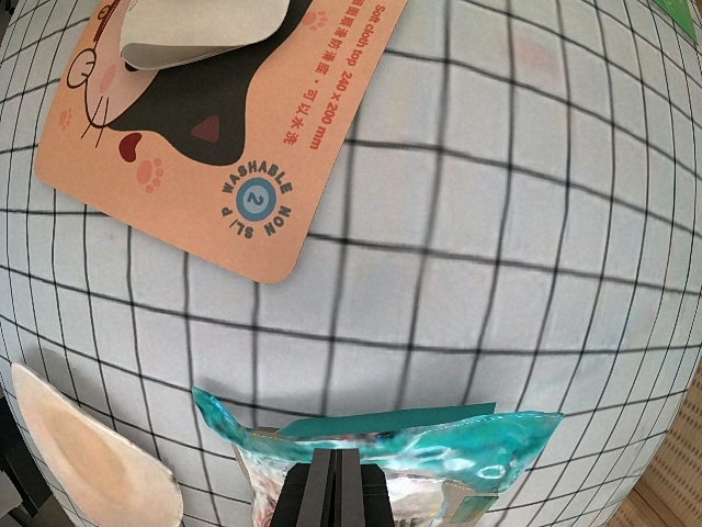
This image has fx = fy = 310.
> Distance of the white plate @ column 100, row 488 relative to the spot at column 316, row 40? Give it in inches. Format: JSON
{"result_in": 15.3}
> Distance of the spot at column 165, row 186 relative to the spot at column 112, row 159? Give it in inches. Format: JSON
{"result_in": 1.7}
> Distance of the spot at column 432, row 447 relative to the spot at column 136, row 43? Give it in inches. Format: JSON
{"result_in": 9.0}
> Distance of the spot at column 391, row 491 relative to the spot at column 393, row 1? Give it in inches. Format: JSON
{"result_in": 9.2}
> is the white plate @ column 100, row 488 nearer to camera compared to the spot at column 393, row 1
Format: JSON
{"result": false}
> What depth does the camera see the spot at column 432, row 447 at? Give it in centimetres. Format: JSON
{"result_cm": 11.5}
